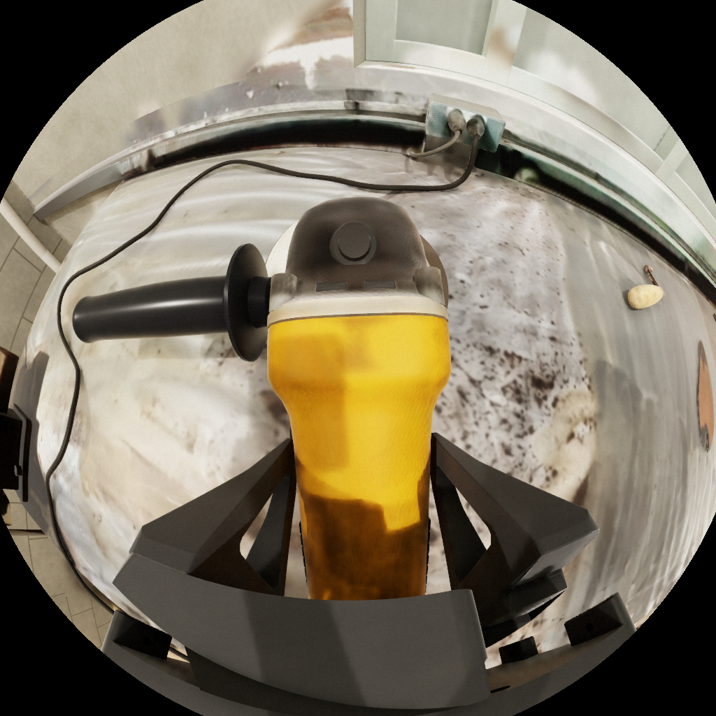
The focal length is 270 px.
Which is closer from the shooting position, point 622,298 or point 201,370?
point 201,370

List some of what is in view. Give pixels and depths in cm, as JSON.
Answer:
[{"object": "yellow angle grinder", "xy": [359, 435], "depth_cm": 8.2}, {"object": "electrical outlet box", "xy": [468, 117], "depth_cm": 21.6}, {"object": "black power cord", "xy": [426, 188], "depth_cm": 27.5}]

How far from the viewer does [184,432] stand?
18.9cm

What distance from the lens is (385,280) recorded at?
0.090 meters

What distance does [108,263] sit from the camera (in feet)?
0.857

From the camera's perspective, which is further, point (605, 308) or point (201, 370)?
point (605, 308)

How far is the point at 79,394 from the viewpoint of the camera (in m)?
0.196

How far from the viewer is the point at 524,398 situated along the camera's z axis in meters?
0.198

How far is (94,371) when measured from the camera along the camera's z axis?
0.676 ft

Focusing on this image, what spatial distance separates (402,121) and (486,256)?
0.238m

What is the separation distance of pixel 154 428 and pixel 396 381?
0.230 metres

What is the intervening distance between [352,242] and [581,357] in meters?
0.261

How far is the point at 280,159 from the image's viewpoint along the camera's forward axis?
12.40 inches

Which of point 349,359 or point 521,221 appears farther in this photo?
point 521,221

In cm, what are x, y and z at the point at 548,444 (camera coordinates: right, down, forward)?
(16.5, 7.5, 18.3)

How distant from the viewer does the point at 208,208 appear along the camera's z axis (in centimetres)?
28.0

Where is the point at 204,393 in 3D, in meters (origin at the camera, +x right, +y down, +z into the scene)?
(-0.130, 0.030, 0.200)

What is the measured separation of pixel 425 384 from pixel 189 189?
1.479 ft
